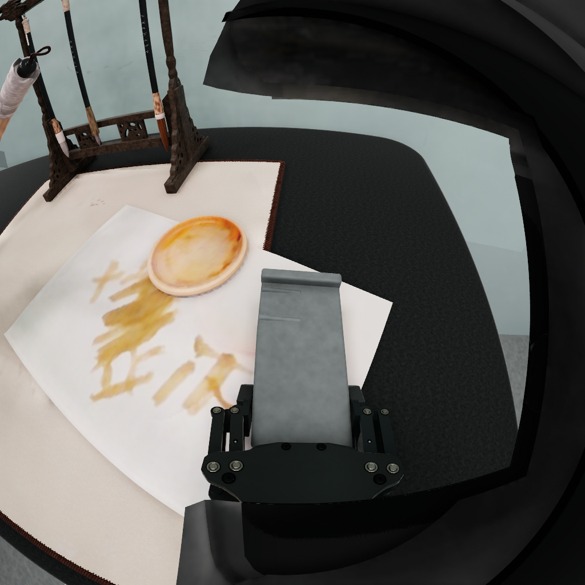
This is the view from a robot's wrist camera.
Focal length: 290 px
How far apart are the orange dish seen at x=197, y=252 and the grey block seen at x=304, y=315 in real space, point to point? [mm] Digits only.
142
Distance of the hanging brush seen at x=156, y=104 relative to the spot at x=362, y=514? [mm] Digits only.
412
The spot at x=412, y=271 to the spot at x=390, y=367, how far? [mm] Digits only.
111
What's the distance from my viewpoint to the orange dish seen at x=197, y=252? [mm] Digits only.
273
